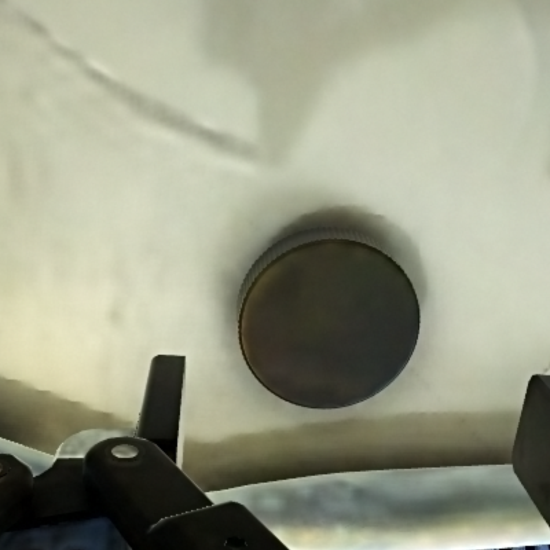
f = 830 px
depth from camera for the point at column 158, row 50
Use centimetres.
21.5 cm from the camera.
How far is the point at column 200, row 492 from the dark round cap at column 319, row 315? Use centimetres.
About 12.4 cm apart.
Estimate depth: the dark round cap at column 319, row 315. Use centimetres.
22.8 cm.
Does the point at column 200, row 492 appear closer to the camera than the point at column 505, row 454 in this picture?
Yes.
